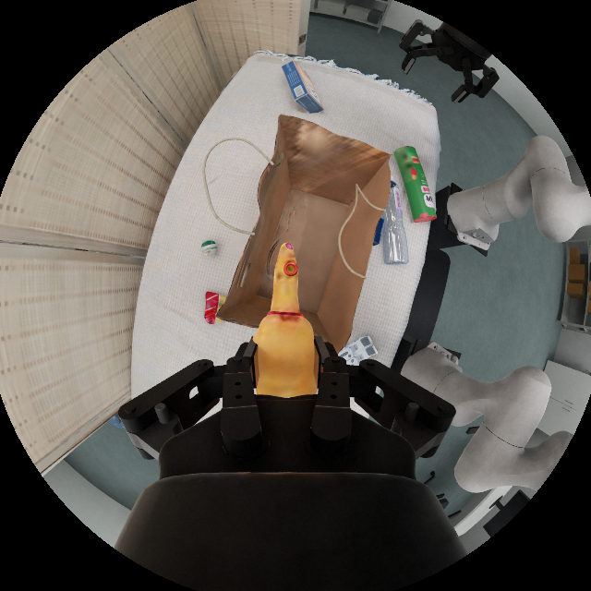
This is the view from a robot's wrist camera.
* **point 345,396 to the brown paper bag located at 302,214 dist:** 471 mm
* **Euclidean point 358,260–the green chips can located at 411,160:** 395 mm
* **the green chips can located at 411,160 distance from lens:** 416 mm
